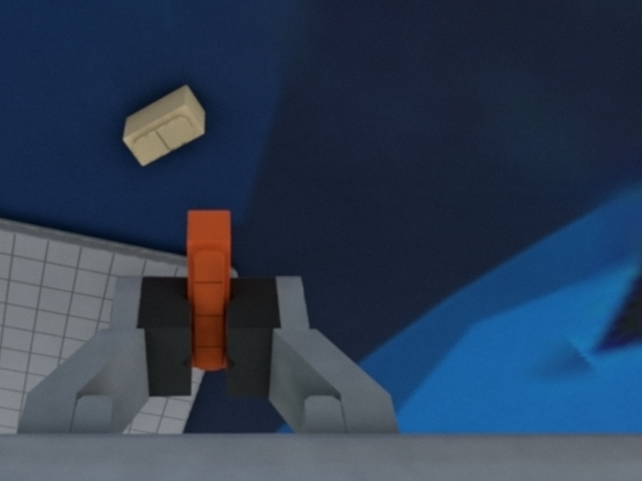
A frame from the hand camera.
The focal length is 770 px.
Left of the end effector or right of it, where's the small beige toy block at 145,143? Left
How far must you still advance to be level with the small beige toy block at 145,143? About 0.9 inches
